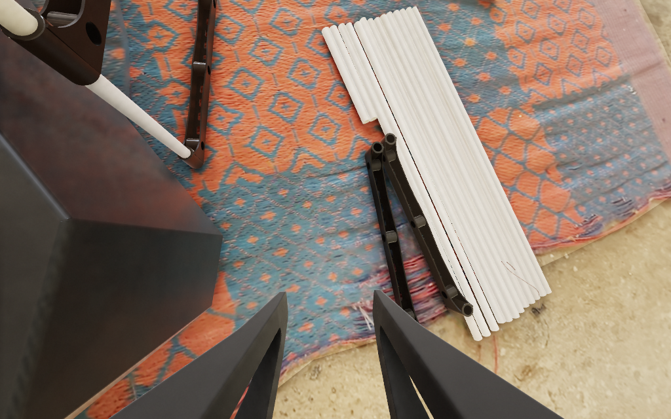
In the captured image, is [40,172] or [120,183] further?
[120,183]

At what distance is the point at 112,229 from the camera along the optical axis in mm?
116

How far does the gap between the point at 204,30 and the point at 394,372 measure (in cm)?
49.8

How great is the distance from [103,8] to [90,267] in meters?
0.180

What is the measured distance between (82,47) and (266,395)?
0.729ft

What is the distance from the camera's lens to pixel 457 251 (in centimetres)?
37.7

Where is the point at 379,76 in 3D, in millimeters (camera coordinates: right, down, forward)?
(76, -232, 398)

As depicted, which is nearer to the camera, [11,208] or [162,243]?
[11,208]

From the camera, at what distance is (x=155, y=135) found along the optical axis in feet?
0.762

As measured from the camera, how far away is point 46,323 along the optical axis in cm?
8.9

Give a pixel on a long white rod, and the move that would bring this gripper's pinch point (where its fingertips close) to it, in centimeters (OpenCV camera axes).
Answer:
[474,211], offset (24.1, -3.8, 28.6)

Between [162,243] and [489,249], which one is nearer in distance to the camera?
[162,243]

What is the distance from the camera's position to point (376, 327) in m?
0.097

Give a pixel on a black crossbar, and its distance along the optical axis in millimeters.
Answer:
(373, 167), 363 millimeters

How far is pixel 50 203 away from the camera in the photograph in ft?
0.305

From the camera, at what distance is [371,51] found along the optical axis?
399 millimetres

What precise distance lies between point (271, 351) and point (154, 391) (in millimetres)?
47

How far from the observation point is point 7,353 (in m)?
0.084

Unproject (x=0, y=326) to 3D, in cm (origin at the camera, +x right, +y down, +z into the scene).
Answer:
(-12.4, 4.3, 8.4)
